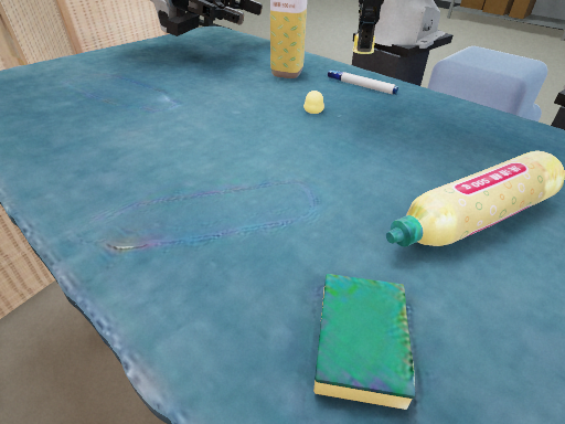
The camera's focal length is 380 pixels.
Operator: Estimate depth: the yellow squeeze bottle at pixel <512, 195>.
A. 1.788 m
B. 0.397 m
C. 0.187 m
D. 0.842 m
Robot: B
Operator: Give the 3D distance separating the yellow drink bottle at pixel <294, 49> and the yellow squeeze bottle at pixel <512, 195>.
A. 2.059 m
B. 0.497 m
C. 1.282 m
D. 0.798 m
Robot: B
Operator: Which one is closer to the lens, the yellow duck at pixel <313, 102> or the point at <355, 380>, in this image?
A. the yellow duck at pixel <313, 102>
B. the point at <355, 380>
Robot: B
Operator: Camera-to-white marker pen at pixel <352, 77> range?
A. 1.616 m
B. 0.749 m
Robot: B
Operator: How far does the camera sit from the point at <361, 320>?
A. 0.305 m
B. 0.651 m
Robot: A
